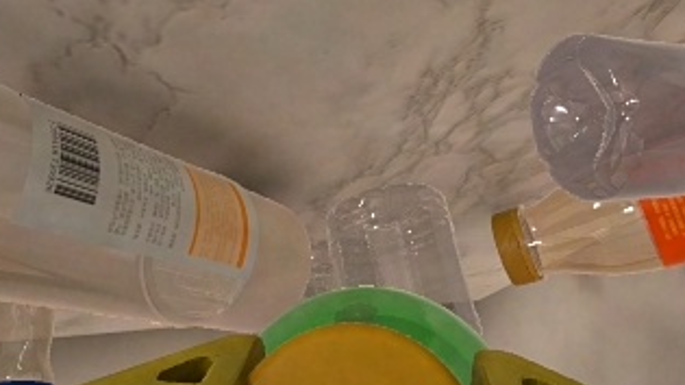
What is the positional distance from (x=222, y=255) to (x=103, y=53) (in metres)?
0.08

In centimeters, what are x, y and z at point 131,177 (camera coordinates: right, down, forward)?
(-6.4, -0.6, 20.4)

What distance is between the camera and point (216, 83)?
21.5 centimetres

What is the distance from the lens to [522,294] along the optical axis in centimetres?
58.3

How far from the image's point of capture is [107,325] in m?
0.47

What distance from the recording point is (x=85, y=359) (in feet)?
1.77

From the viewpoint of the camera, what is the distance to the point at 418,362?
0.08m

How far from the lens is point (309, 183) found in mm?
307

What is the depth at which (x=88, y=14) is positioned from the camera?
173mm

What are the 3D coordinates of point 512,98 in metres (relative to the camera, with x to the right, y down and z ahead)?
(0.068, -0.039, 0.264)

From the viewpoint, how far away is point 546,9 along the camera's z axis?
0.21 metres
